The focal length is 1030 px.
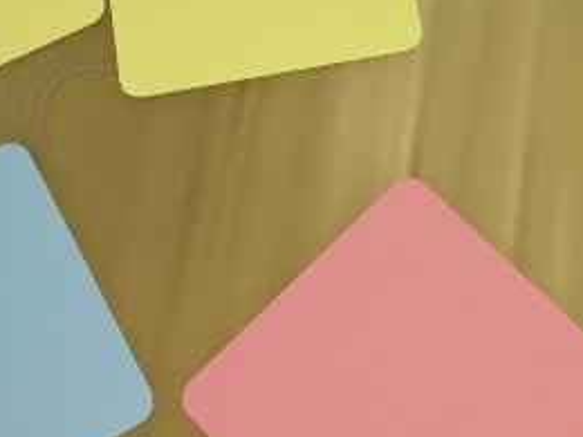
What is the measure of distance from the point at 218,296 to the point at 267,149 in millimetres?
38

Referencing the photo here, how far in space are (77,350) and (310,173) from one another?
0.068 m

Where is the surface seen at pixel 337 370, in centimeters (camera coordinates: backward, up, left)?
(-23.4, -3.5, -1.1)

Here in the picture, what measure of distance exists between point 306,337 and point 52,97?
8.9 centimetres

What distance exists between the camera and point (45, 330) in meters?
0.245

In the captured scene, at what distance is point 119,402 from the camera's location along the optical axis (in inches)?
9.37

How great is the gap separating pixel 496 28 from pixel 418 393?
94mm

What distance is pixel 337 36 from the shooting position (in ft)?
0.844

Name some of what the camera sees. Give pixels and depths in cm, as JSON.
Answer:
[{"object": "pink card", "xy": [389, 408], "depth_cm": 23.0}, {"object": "blue card", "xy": [21, 364], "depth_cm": 24.3}]

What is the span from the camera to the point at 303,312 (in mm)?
239

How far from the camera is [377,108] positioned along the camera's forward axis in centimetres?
25.3

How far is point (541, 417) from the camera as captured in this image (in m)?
0.226

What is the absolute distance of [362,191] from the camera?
24.7 centimetres

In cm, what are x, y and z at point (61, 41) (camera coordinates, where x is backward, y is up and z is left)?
(-26.7, 4.5, 5.8)

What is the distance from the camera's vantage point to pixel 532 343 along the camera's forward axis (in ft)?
0.757
